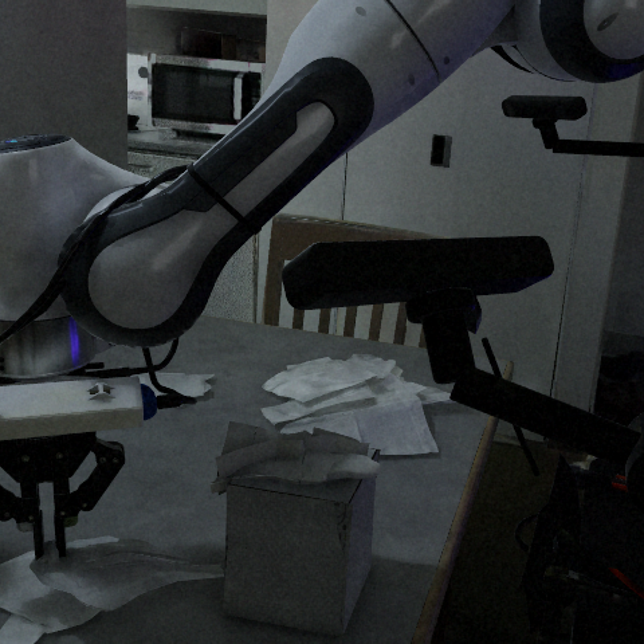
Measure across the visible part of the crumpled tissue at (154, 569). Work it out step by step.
Physical size ≈ 15.2 cm
Edge pixels: (37, 578), (221, 565)
Size in the image = √((221 - 37)² + (578 - 565)²) = 184 px
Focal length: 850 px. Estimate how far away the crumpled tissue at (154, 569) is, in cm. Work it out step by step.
Depth = focal length · physical size / size in the image = 850 · 15.2 / 184 = 70.2 cm
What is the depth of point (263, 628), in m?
0.74
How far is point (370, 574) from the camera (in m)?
0.84
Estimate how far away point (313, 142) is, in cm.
58.9
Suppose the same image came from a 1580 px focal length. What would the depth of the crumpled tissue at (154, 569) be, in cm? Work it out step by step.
Depth = focal length · physical size / size in the image = 1580 · 15.2 / 184 = 130.5 cm
